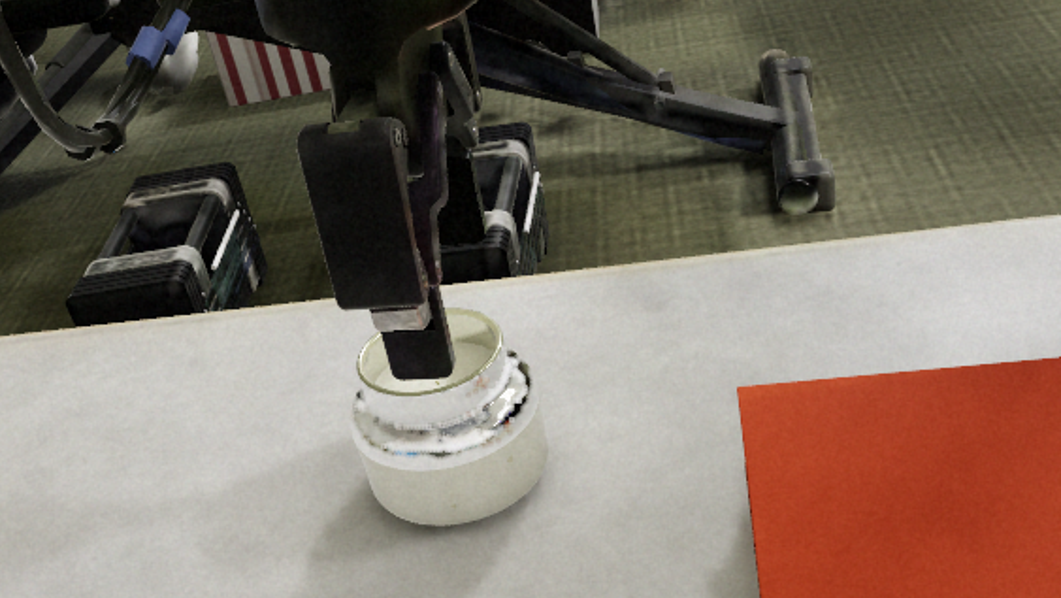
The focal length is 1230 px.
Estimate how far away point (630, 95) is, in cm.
162.1
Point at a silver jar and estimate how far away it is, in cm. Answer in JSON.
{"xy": [443, 472], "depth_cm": 48.3}
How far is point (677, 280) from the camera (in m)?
0.620
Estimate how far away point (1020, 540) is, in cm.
38.0
